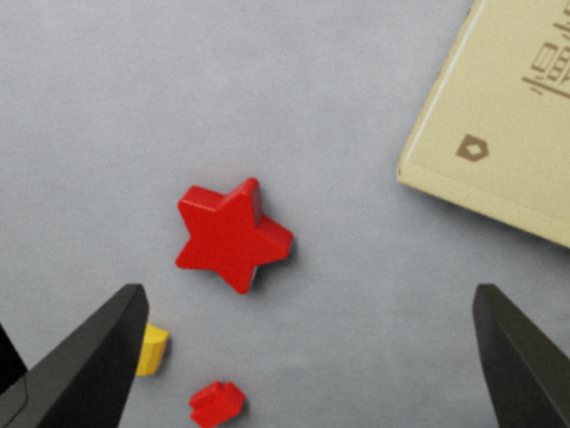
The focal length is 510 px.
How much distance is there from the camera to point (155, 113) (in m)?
0.267

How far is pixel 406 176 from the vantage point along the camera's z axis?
0.219 metres

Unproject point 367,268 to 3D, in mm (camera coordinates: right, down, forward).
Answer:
(46, 30, 281)

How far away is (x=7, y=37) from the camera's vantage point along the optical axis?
0.266 m

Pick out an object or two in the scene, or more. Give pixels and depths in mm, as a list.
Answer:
- red star (224, 246): 273 mm

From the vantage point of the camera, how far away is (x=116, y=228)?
12.10 inches

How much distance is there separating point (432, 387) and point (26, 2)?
0.303m

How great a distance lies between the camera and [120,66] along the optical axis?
10.22 inches

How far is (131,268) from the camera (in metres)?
0.319

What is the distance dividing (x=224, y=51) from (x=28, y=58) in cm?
10.4

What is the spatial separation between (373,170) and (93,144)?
0.493 feet

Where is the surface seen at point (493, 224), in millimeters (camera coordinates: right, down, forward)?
(106, 5, 253)

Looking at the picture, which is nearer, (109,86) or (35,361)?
(109,86)

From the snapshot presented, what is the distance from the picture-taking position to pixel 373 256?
0.909 feet

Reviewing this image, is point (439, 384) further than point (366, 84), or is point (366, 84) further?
point (439, 384)

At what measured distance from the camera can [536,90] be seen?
19.1 cm

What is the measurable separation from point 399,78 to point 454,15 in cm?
3.5

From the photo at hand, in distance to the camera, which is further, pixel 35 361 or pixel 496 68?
pixel 35 361
